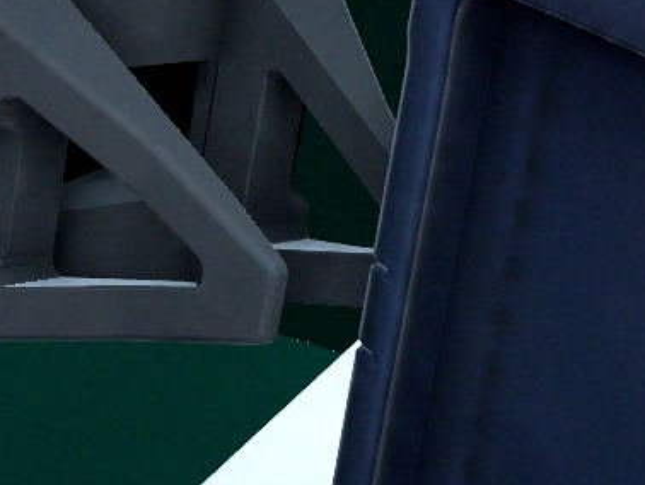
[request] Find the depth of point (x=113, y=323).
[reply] 48.5 cm
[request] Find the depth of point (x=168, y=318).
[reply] 47.7 cm
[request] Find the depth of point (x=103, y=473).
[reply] 212.4 cm
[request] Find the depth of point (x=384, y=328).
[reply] 46.0 cm
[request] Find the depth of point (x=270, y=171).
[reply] 53.6 cm
